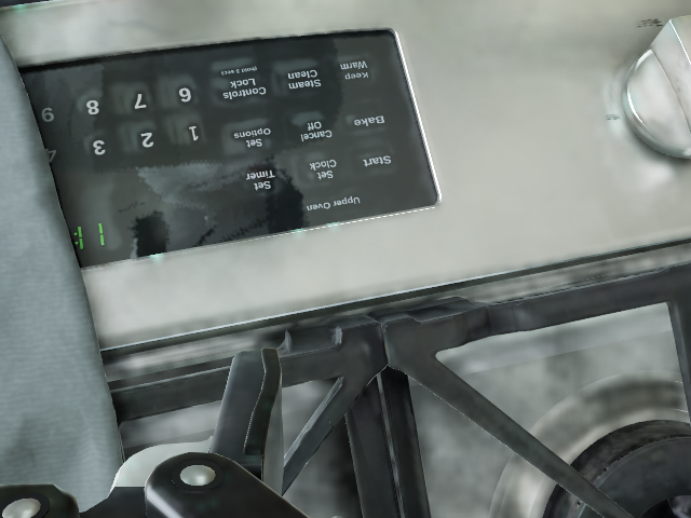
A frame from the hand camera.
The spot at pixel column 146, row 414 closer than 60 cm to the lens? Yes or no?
yes
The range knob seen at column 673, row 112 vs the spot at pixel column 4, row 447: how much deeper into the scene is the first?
6.1 cm
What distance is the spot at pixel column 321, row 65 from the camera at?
41.7 cm
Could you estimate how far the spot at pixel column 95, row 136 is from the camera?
39.7 cm
